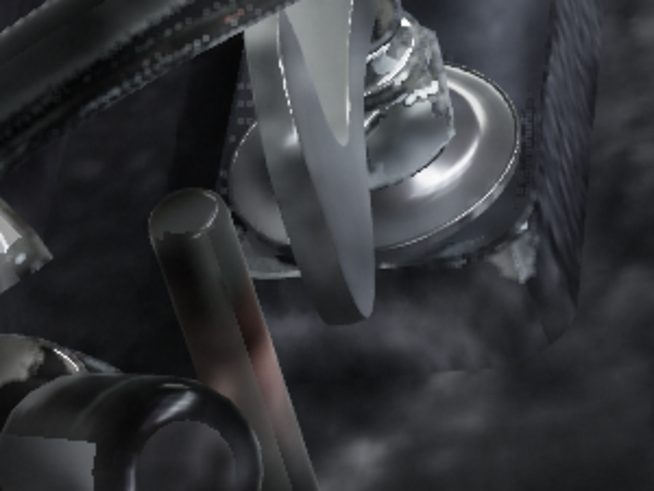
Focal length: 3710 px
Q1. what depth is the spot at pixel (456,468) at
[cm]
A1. 51.9 cm

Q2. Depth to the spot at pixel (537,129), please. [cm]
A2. 54.2 cm

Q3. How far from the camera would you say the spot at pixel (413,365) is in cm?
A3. 53.5 cm

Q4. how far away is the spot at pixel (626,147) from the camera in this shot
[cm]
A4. 56.4 cm

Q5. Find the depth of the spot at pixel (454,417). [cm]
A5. 52.7 cm

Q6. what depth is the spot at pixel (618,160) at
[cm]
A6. 56.2 cm

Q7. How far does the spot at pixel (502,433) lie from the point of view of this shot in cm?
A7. 52.3 cm

